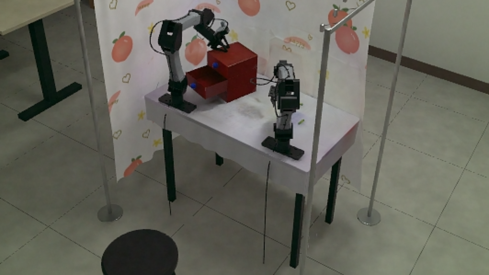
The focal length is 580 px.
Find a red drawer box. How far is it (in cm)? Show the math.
Pixel: (210, 78)
Edges: (216, 50), (232, 101)
Apparent span = √((232 - 216)² + (101 - 50)²) = 53 px
Physical span ≈ 26.9 cm
Distance = focal length · physical span / apparent span = 580 · 26.9 / 53 = 294.4 cm
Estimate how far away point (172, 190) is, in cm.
333.6
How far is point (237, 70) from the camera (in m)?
2.905
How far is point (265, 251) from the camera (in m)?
3.123
